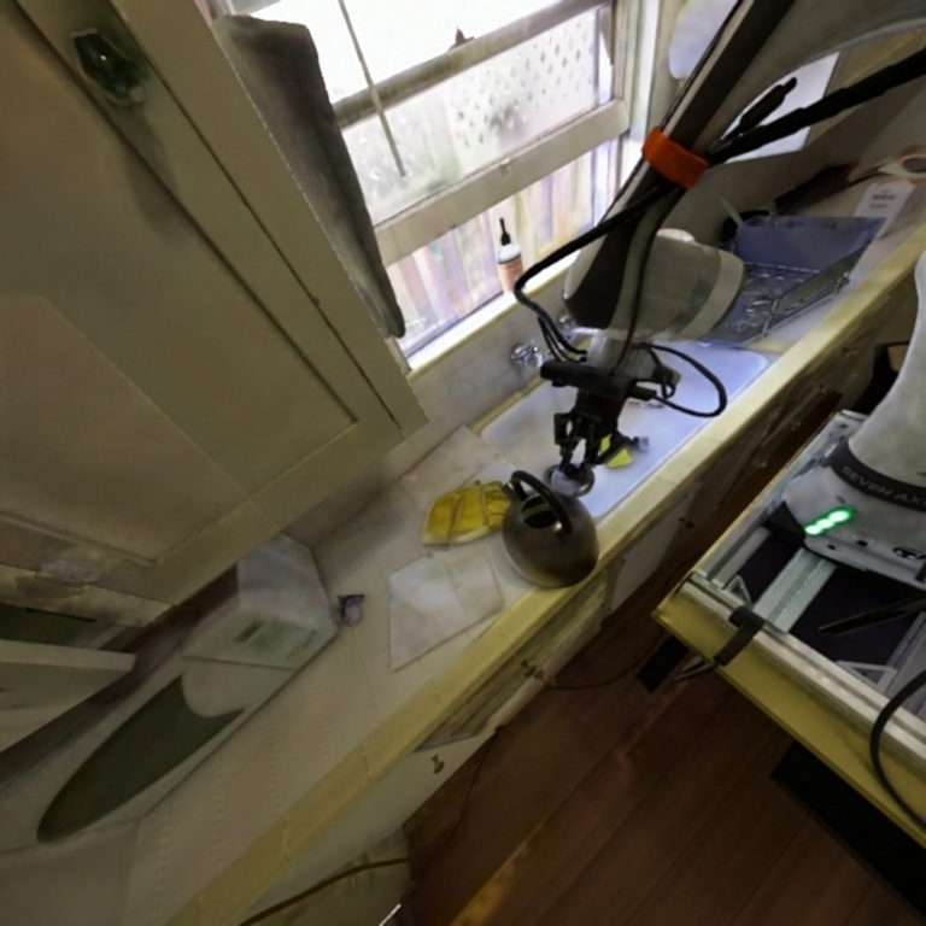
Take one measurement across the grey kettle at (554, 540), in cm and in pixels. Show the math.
True span ≈ 19.4 cm
Edge pixels: (504, 514), (596, 562)
Span in the image = √((596 - 504)² + (562 - 514)²) = 104 px
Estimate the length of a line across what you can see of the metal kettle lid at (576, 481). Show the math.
True span ≈ 7.4 cm
Edge pixels: (554, 471), (591, 489)
Span in the image = √((591 - 554)² + (489 - 471)²) = 41 px
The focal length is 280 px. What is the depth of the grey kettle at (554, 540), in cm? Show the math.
Depth = focal length · true span / span in the image = 280 · 19.4 / 104 = 52.2 cm
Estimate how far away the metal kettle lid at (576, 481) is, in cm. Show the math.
Depth = focal length · true span / span in the image = 280 · 7.4 / 41 = 50.5 cm
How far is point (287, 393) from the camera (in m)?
0.34
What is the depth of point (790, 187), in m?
1.25
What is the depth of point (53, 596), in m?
0.31
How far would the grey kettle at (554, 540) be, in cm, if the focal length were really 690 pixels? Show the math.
Depth = focal length · true span / span in the image = 690 · 19.4 / 104 = 128.7 cm
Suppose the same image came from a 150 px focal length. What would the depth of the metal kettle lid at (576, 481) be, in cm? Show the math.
Depth = focal length · true span / span in the image = 150 · 7.4 / 41 = 27.1 cm
